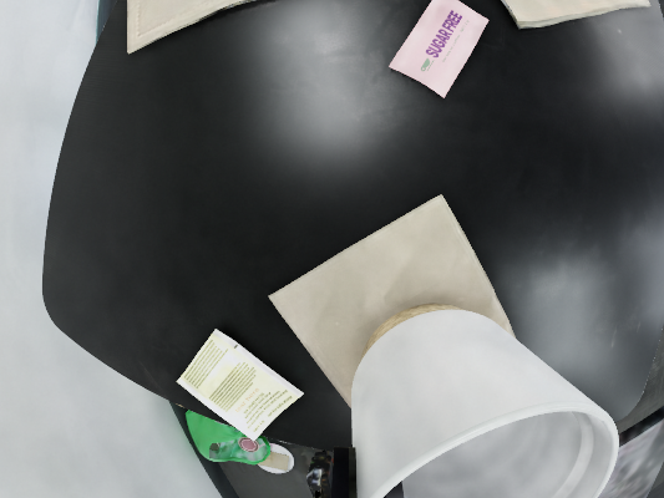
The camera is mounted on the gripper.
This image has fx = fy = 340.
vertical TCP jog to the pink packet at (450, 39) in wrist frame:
18.5 centimetres up
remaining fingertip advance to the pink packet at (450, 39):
7.8 centimetres
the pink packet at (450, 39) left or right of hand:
Right
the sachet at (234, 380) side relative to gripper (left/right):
Left
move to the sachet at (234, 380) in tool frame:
7.5 centimetres left, 1.4 centimetres down, 8.2 centimetres forward
